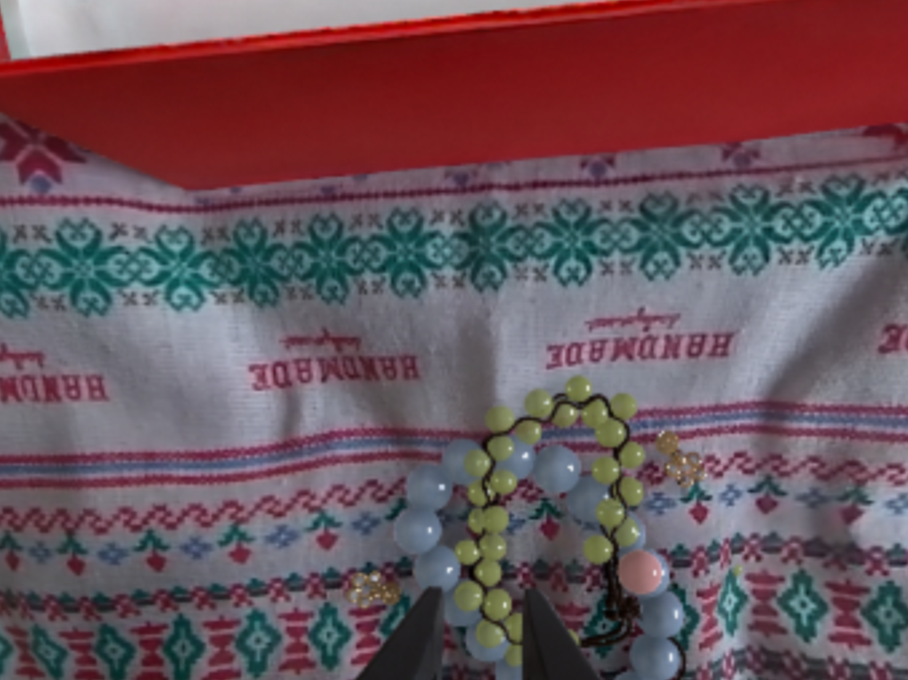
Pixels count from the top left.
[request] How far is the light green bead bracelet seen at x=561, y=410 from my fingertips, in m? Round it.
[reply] 0.05 m
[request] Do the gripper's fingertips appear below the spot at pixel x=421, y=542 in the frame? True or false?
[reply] True
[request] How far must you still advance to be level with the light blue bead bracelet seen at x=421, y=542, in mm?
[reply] 25 mm
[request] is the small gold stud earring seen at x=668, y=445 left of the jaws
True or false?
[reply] False
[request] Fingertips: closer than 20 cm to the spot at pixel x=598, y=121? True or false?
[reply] True
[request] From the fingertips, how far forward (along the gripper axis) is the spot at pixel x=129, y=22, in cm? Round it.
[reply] 2 cm
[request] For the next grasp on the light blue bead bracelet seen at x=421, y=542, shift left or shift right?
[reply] Left
